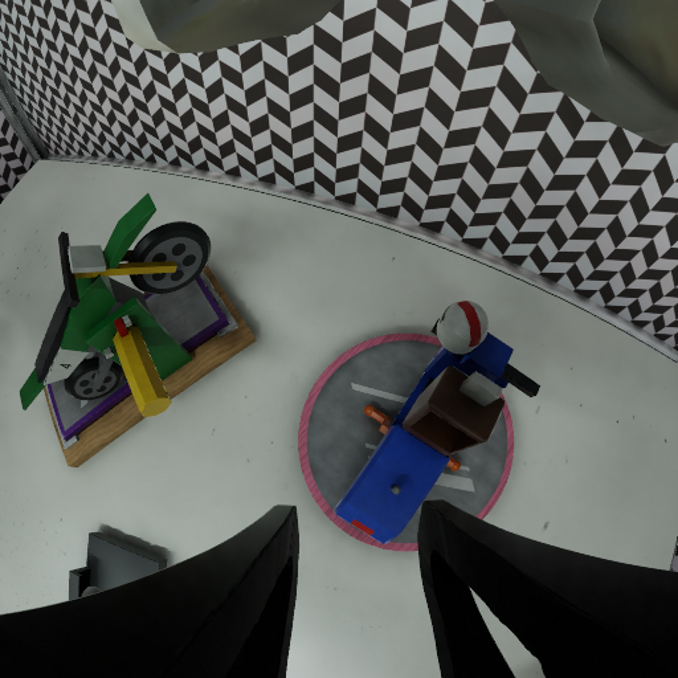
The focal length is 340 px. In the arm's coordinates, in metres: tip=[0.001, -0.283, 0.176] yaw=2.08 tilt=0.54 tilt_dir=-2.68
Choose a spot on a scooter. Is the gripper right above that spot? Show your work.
Scooter: pixel (408, 458)
Spot straight below the gripper: (340, 495)
Gap right in the image ≈ 0.036 m
Gap up in the image ≈ 0.021 m
Image right, in the arm's axes = (cos(yaw), sin(yaw)) = (cos(2.08), sin(2.08)) = (-0.487, 0.873)
Image up, in the arm's axes = (-sin(yaw), cos(yaw)) = (-0.873, -0.487)
Move = gap right × image right + gap up × image up = 0.036 × (-0.487, 0.873) + 0.021 × (-0.873, -0.487) = (-0.036, 0.021) m
Target = tip + move = (0.001, -0.283) + (-0.036, 0.021) = (-0.035, -0.262) m
Length of the move = √((-0.036)² + 0.021²) = 0.042 m
Lined up (within 0.02 m)? 0.042 ≥ 0.02, so no
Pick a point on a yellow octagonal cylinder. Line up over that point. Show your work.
Yellow octagonal cylinder: pixel (141, 358)
Spot straight below the gripper: (340, 495)
Gap right in the image ≈ -0.113 m
Gap up in the image ≈ 0.068 m
Image right, in the arm's axes = (cos(yaw), sin(yaw)) = (cos(2.08), sin(2.08)) = (-0.487, 0.873)
Image up, in the arm's axes = (-sin(yaw), cos(yaw)) = (-0.873, -0.487)
Move = gap right × image right + gap up × image up = -0.113 × (-0.487, 0.873) + 0.068 × (-0.873, -0.487) = (-0.004, -0.132) m
Target = tip + move = (0.001, -0.283) + (-0.004, -0.132) = (-0.003, -0.415) m
Length of the move = √((-0.004)² + (-0.132)²) = 0.132 m
Lined up before moving (within 0.02 m)? 0.132 ≥ 0.02, so no
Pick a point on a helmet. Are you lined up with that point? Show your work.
Helmet: pixel (452, 333)
Spot straight below the gripper: (340, 495)
Gap right in the image ≈ 0.041 m
Gap up in the image ≈ 0.068 m
Image right, in the arm's axes = (cos(yaw), sin(yaw)) = (cos(2.08), sin(2.08)) = (-0.487, 0.873)
Image up, in the arm's axes = (-sin(yaw), cos(yaw)) = (-0.873, -0.487)
Move = gap right × image right + gap up × image up = 0.041 × (-0.487, 0.873) + 0.068 × (-0.873, -0.487) = (-0.079, 0.003) m
Target = tip + move = (0.001, -0.283) + (-0.079, 0.003) = (-0.078, -0.280) m
Length of the move = √((-0.079)² + 0.003²) = 0.079 m
Lined up (within 0.02 m)? 0.079 ≥ 0.02, so no
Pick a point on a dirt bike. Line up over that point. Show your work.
Dirt bike: pixel (172, 252)
Spot straight below the gripper: (340, 495)
Gap right in the image ≈ -0.099 m
Gap up in the image ≈ 0.128 m
Image right, in the arm's axes = (cos(yaw), sin(yaw)) = (cos(2.08), sin(2.08)) = (-0.487, 0.873)
Image up, in the arm's axes = (-sin(yaw), cos(yaw)) = (-0.873, -0.487)
Move = gap right × image right + gap up × image up = -0.099 × (-0.487, 0.873) + 0.128 × (-0.873, -0.487) = (-0.064, -0.149) m
Target = tip + move = (0.001, -0.283) + (-0.064, -0.149) = (-0.063, -0.432) m
Length of the move = √((-0.064)² + (-0.149)²) = 0.162 m
Lined up before moving (within 0.02 m)? 0.162 ≥ 0.02, so no
